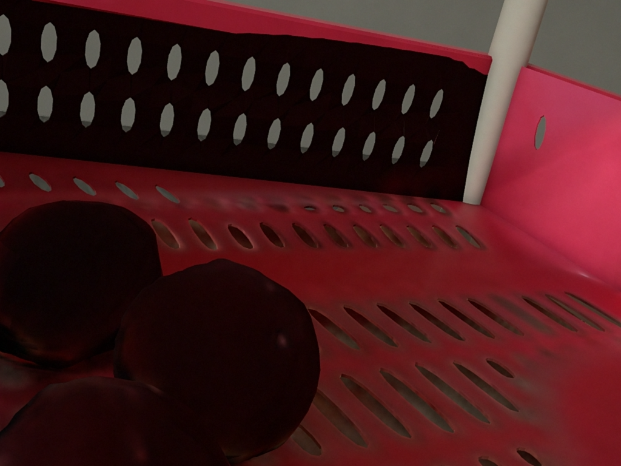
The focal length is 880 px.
If I'm looking through this camera, how far away is the surface at [19, 150] in cm? Format: JSON
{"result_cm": 45.6}
Is the surface at [64, 219] more remote from the camera than the surface at [459, 114]? Format: JSON
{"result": false}
how far away is the surface at [372, 199] from the camera in this shot
Measure in cm. Format: JSON
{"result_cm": 53.9}
How far is the surface at [431, 344] from where the picture was taken in cm? Format: JSON
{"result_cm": 35.5}
From this vantage point, how far off is the surface at [407, 310] in cm? Format: JSON
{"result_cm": 38.3}
